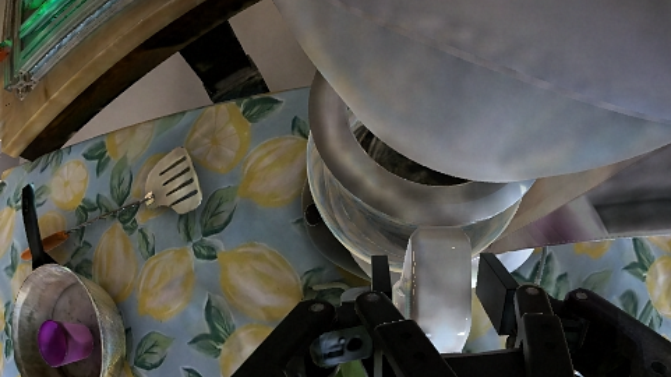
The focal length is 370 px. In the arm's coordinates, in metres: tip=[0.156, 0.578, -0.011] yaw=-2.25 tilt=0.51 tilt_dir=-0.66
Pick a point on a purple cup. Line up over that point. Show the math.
Purple cup: pixel (69, 337)
Where the gripper would land: (423, 275)
Error right in the image ~ -0.338 m
Error up in the image ~ -0.059 m
Image right, in the arm's axes = (cos(yaw), sin(yaw)) = (cos(-2.25), sin(-2.25)) = (-0.628, -0.778)
Image up, in the arm's axes = (-sin(yaw), cos(yaw)) = (0.778, -0.628)
Move = error right * image right + error up * image up = -0.338 * (-0.628, -0.778) + (-0.059) * (0.778, -0.628) = (0.166, 0.300) m
Target = tip + move = (0.156, 0.578) + (0.166, 0.300) = (0.322, 0.878) m
Length of the move = sqrt(0.166**2 + 0.300**2) = 0.343 m
Lined up already (within 0.02 m)? 0.343 >= 0.02, so no
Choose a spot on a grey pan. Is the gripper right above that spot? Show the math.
Grey pan: pixel (70, 292)
Where the gripper would land: (423, 275)
Error right in the image ~ -0.384 m
Error up in the image ~ -0.013 m
Image right, in the arm's axes = (cos(yaw), sin(yaw)) = (cos(-2.25), sin(-2.25)) = (-0.628, -0.778)
Image up, in the arm's axes = (-sin(yaw), cos(yaw)) = (0.778, -0.628)
Move = error right * image right + error up * image up = -0.384 * (-0.628, -0.778) + (-0.013) * (0.778, -0.628) = (0.231, 0.307) m
Target = tip + move = (0.156, 0.578) + (0.231, 0.307) = (0.387, 0.885) m
Length of the move = sqrt(0.231**2 + 0.307**2) = 0.384 m
Lined up (within 0.02 m)? 0.384 >= 0.02, so no
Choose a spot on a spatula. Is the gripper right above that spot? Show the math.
Spatula: pixel (155, 201)
Where the gripper would land: (423, 275)
Error right in the image ~ -0.253 m
Error up in the image ~ 0.086 m
Image right, in the arm's axes = (cos(yaw), sin(yaw)) = (cos(-2.25), sin(-2.25)) = (-0.628, -0.778)
Image up, in the arm's axes = (-sin(yaw), cos(yaw)) = (0.778, -0.628)
Move = error right * image right + error up * image up = -0.253 * (-0.628, -0.778) + 0.086 * (0.778, -0.628) = (0.226, 0.143) m
Target = tip + move = (0.156, 0.578) + (0.226, 0.143) = (0.382, 0.721) m
Length of the move = sqrt(0.226**2 + 0.143**2) = 0.267 m
Lined up (within 0.02 m)? 0.267 >= 0.02, so no
